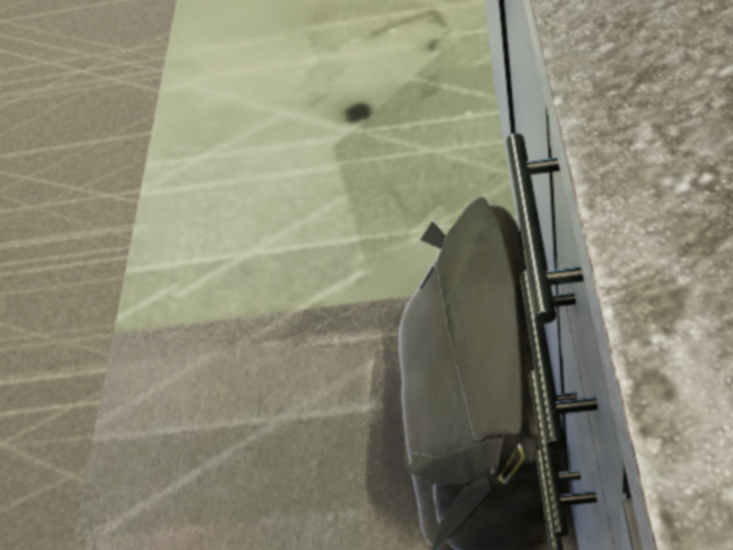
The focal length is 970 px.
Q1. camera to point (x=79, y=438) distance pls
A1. 1.5 m.

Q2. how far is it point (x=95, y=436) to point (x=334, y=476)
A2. 0.4 m.

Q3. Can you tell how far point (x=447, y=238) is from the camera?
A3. 1.3 m.

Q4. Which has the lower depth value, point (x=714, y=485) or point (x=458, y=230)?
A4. Point (x=714, y=485).

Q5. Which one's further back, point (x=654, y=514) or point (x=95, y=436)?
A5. Point (x=95, y=436).

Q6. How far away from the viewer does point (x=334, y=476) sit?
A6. 1.4 m.

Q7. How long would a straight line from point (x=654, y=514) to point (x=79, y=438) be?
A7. 1.3 m.

